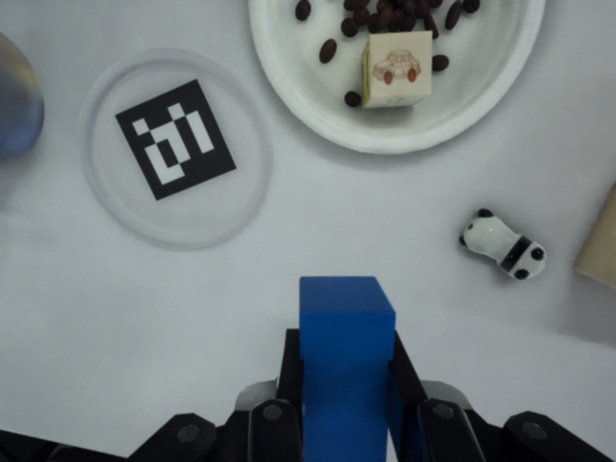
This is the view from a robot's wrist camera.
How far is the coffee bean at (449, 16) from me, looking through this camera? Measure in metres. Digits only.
0.184
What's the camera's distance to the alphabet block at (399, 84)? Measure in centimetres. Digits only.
16.8
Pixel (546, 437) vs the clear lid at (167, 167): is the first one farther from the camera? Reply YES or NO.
NO
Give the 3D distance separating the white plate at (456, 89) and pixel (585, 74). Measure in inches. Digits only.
3.0
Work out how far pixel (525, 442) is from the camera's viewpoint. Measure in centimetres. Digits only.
7.4
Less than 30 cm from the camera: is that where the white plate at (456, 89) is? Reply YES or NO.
YES
